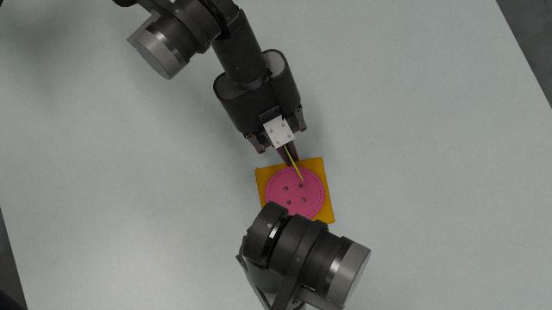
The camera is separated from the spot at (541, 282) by one hundred twenty-eight centimetres.
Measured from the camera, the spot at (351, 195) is one hundred thirty-three centimetres away.
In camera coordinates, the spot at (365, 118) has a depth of one hundred thirty-seven centimetres.
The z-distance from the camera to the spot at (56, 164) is one hundred thirty-six centimetres.
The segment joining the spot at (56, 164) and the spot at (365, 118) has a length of forty-three centimetres.
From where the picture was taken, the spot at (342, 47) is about one hundred forty-one centimetres away.
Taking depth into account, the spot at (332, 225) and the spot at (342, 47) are twenty-seven centimetres apart.
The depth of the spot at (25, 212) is one hundred thirty-four centimetres.
